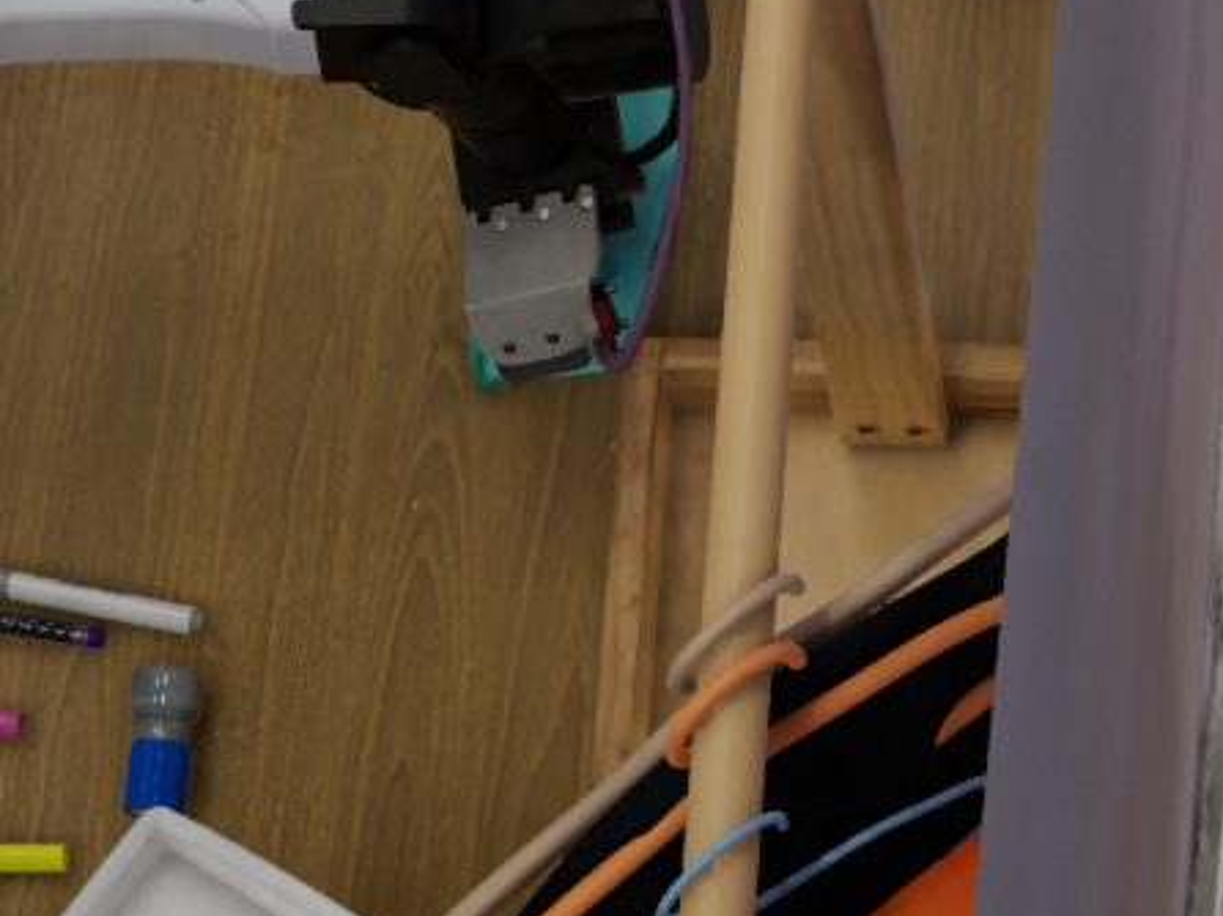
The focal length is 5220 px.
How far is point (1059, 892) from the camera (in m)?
1.602
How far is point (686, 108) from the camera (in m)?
2.136
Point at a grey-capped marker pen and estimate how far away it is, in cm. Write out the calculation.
Pixel: (160, 618)
Endpoints: (8, 584), (207, 624)
Span in pixels = sqrt((207 - 8)^2 + (624 - 584)^2) = 203 px
True span: about 9.4 cm
Distance = focal length * true span / span in pixels = 5220 * 9.4 / 203 = 241.7 cm
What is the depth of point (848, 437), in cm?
235.0
